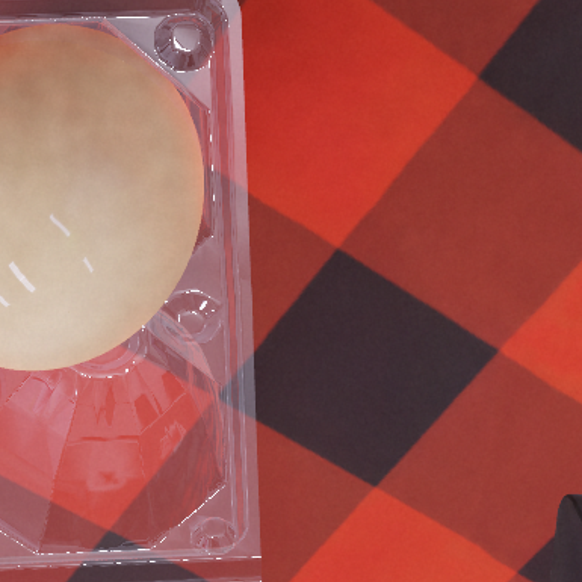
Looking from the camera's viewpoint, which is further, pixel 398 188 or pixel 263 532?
pixel 263 532

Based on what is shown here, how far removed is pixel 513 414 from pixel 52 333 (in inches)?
4.74

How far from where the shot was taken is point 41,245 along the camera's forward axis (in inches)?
5.39

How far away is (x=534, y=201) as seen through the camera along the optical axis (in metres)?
0.211

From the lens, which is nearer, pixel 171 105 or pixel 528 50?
pixel 171 105

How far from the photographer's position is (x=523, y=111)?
202mm

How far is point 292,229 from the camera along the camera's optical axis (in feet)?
0.693

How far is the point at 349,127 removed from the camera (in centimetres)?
20.2

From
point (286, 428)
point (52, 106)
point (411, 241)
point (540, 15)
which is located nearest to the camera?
point (52, 106)

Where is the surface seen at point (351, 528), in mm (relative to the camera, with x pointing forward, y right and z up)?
(247, 13, -50)

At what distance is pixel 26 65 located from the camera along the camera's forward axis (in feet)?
0.489

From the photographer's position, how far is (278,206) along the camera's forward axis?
209 mm

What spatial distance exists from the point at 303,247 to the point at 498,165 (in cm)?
3.9

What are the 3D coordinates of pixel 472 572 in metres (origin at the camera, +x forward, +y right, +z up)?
(0.255, 0.040, -0.061)

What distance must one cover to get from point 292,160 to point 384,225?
0.022m

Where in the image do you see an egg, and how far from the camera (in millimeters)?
(64, 265), 138 millimeters

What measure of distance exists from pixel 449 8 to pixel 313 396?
0.269 feet

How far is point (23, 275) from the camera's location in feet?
0.449
